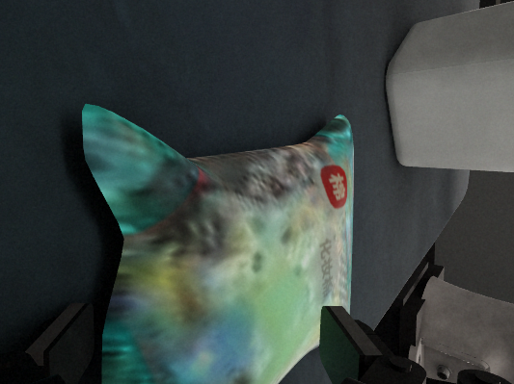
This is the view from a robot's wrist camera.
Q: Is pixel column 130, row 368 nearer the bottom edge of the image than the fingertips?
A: Yes.
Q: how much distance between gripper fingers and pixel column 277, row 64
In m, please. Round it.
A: roughly 0.16 m
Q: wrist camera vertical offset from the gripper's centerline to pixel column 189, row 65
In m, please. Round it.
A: Nudge it 0.11 m up.
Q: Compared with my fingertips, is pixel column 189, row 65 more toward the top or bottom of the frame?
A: Pixel column 189, row 65 is nearer the top of the frame than the fingertips.
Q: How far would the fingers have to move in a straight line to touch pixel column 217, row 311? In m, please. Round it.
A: Approximately 0.01 m.
